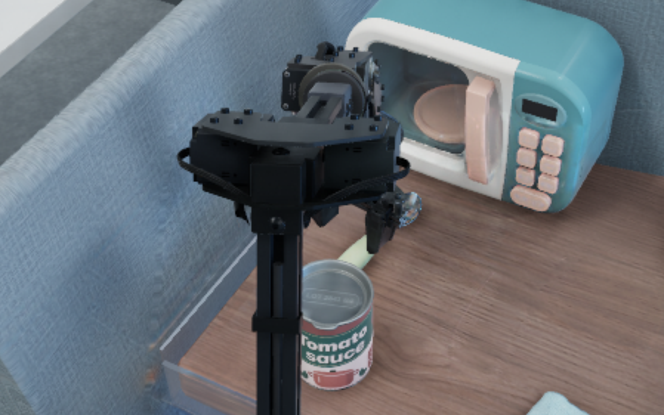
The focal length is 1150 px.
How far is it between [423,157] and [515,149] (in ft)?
0.332

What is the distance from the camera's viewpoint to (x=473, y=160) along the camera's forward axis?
1005mm

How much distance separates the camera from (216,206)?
1.062m

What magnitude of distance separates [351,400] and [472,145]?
0.249 meters

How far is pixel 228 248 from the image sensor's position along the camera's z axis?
1.086 m

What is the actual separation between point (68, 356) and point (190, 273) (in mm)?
152

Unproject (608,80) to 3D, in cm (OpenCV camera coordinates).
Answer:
(23.4, -10.8, 96.4)

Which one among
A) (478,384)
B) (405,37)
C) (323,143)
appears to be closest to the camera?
(323,143)

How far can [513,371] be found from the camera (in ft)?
3.006

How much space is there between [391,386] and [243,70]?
13.32 inches

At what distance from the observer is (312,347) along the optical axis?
0.875 metres

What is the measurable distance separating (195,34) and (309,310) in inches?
11.37

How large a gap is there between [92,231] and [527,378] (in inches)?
14.53

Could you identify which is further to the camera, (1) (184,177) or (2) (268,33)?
(2) (268,33)

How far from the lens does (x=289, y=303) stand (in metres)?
0.562

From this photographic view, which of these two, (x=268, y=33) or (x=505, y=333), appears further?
(x=268, y=33)

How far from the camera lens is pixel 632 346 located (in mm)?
929

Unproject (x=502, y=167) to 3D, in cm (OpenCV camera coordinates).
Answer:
(15.1, -3.6, 101.7)

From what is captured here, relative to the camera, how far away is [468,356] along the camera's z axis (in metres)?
0.928

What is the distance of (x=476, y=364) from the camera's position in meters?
0.923

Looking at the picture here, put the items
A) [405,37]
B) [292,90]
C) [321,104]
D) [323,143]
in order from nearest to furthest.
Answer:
[323,143] < [321,104] < [292,90] < [405,37]

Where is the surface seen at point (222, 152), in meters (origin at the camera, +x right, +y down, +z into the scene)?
(-0.054, -0.027, 0.567)
